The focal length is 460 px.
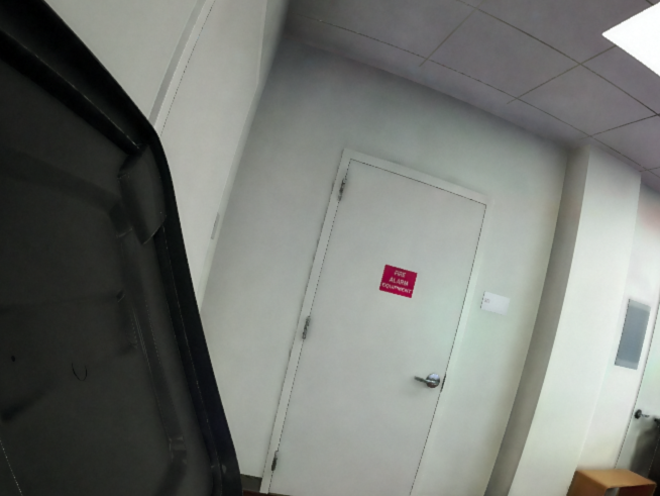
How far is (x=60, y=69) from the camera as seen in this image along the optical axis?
10.85 inches

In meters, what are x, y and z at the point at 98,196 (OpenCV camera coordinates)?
(-0.206, -0.048, 0.371)

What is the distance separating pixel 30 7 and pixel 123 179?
0.742 feet

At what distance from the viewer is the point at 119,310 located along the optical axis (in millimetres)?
403

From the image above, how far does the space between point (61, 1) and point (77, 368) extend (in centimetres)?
26.9

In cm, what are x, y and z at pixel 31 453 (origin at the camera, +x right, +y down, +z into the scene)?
(-16.4, 10.6, 19.3)

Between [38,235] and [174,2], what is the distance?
1.329 feet

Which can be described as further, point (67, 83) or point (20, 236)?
point (67, 83)

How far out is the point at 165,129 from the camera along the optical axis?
2.185 feet

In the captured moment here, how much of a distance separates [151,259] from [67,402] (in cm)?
23.5

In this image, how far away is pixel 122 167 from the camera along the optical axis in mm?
420

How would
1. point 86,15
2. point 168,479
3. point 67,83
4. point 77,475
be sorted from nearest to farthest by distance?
point 77,475, point 67,83, point 86,15, point 168,479

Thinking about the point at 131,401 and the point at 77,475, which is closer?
the point at 77,475

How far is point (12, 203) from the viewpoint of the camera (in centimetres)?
23.6

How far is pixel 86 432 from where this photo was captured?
0.27m

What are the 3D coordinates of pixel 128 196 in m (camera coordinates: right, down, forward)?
(-0.200, -0.053, 0.423)

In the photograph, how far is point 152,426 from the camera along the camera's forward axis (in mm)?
389

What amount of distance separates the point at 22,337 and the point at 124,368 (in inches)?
5.93

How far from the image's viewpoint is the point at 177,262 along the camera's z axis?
0.51 meters

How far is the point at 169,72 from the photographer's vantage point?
612mm

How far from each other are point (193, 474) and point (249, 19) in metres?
1.06

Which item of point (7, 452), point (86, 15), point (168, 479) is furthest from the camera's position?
point (168, 479)
